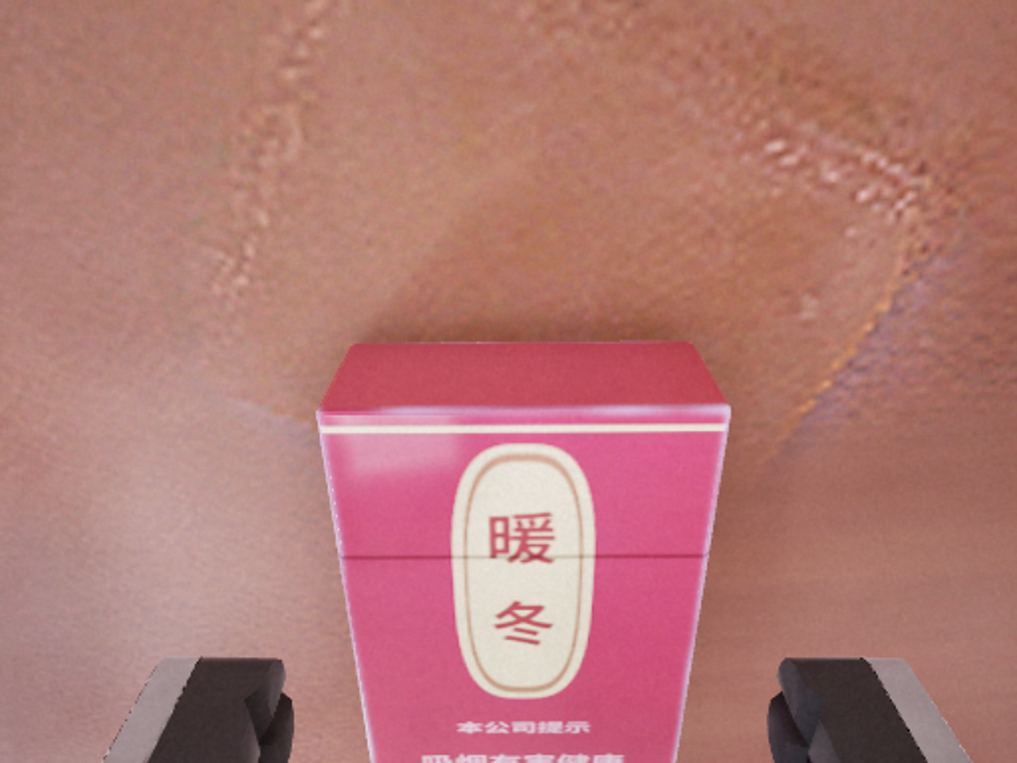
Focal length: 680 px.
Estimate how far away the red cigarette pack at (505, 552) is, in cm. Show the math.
Real size ≈ 5.5 cm
Edge pixels: (337, 552), (709, 552)
Apparent size = 709 − 337 = 372 px
Distance from the camera = focal length × real size / apparent size = 680 × 5.5 / 372 = 10.1 cm
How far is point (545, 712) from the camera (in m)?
0.117
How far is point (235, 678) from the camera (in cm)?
8.4
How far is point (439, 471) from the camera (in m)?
0.094
